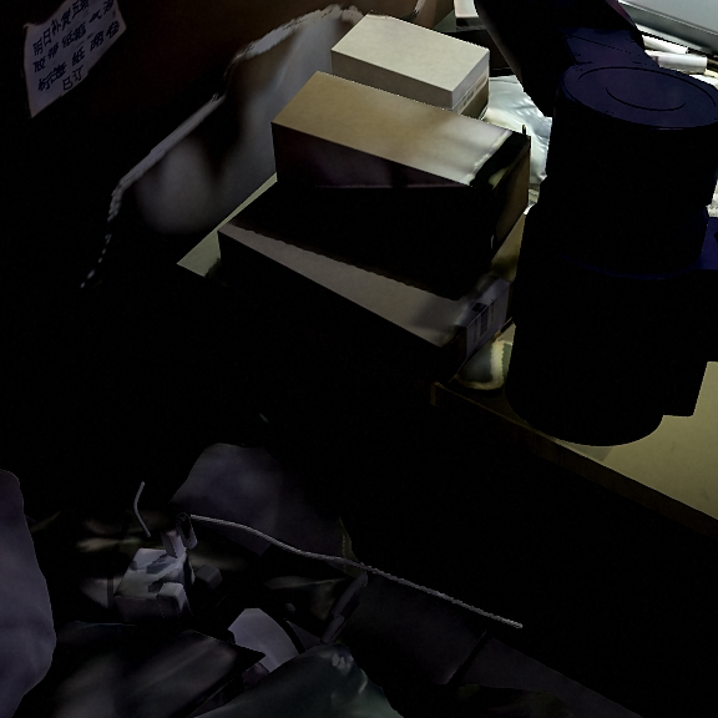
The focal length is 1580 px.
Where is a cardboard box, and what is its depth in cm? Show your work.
Location: (352, 157)
Edge pixels: (275, 117), (528, 201)
Span in the image = √((528 − 275)² + (201 − 117)²) = 267 px
Actual span ≈ 21.9 cm
Distance = focal length × actual span ÷ span in the image = 1580 × 21.9 ÷ 267 = 129.6 cm
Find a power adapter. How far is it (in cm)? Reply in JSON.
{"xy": [166, 602], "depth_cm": 110.6}
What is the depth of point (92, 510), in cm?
121.0
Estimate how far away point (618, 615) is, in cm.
134.0
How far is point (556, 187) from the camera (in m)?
0.668
